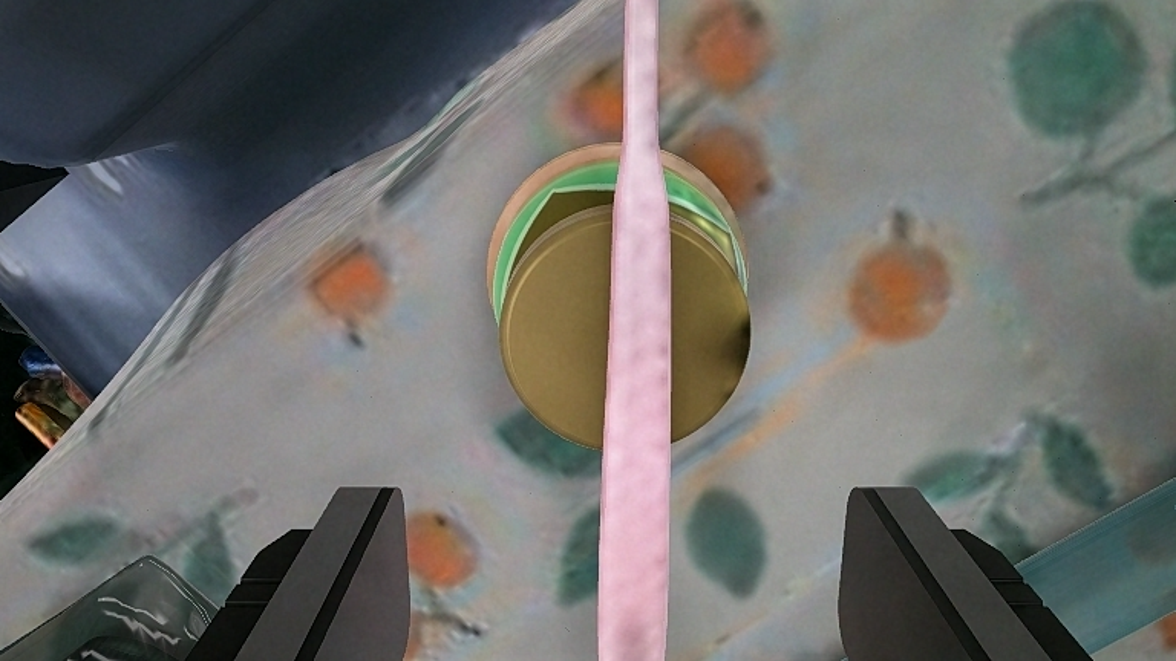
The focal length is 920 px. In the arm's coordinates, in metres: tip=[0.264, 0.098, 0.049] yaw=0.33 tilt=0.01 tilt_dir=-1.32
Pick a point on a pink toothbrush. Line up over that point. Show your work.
Pink toothbrush: at (623, 442)
Where the gripper would land: (613, 389)
Error right in the picture ≈ 0.002 m
Error up in the picture ≈ -0.010 m
Picture right, in the arm's axes = (cos(yaw), sin(yaw)) = (cos(0.33), sin(0.33)) = (0.946, 0.324)
Picture up, in the arm's axes = (-sin(yaw), cos(yaw)) = (-0.324, 0.946)
Move = error right * picture right + error up * picture up = 0.002 * (0.946, 0.324) + (-0.010) * (-0.324, 0.946) = (0.005, -0.009) m
Goal = tip + move = (0.264, 0.098) + (0.005, -0.009) = (0.269, 0.089) m
Distance to move = sqrt(0.005^2 + (-0.009)^2) = 0.010 m
Already lined up (within 0.02 m)? 0.010 < 0.02, so yes
